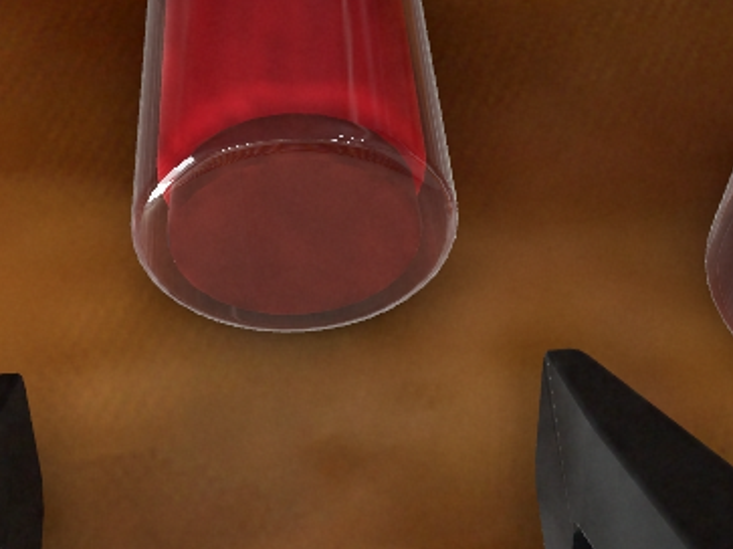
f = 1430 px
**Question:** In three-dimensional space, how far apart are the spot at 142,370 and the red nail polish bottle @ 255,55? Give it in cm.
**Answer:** 3.5 centimeters

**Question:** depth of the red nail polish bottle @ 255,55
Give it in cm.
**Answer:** 12.3 centimeters

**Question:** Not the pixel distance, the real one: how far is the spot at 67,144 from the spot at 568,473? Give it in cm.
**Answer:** 7.4 centimeters

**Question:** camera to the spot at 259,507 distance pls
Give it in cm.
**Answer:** 13.1 centimeters

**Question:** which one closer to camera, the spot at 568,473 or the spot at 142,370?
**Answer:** the spot at 568,473

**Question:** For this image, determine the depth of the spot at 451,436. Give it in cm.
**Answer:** 13.6 centimeters

